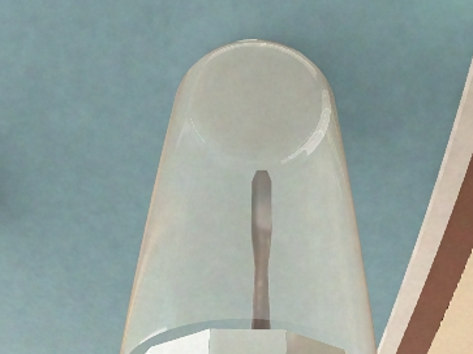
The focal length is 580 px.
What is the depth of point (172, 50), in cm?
22.7
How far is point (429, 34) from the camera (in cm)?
22.2
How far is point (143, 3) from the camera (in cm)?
21.3
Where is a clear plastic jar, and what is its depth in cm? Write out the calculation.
Location: (231, 225)
Endpoints: (136, 266), (363, 266)
Span in pixels = 363 - 136 = 227 px
Real span ≈ 5.9 cm
Distance from the camera = focal length · real span / span in pixels = 580 · 5.9 / 227 = 15.1 cm
